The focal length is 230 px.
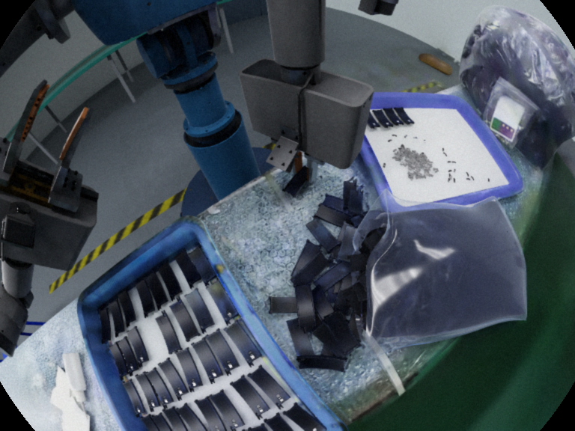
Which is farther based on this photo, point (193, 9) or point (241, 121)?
point (241, 121)

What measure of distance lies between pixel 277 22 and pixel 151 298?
0.346 meters

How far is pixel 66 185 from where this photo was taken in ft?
0.382

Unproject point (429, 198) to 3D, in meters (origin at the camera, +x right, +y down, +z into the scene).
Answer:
(0.218, -0.026, 0.305)

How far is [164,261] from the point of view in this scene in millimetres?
296

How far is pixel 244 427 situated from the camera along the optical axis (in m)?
0.187

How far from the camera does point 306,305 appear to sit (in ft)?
0.814

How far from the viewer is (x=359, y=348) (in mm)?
231

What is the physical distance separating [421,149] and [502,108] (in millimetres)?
245

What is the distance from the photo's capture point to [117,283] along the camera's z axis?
0.267 meters

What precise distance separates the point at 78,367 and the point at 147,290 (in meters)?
0.223

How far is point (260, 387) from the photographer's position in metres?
0.213

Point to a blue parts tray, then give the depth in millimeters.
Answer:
[279, 363], 199 millimeters

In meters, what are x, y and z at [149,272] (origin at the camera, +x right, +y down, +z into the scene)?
(-0.204, 0.085, 0.289)

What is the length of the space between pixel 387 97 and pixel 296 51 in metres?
0.326

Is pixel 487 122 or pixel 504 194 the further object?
pixel 487 122

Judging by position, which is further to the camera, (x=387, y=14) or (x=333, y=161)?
(x=387, y=14)

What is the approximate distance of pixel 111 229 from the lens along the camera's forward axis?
1191mm
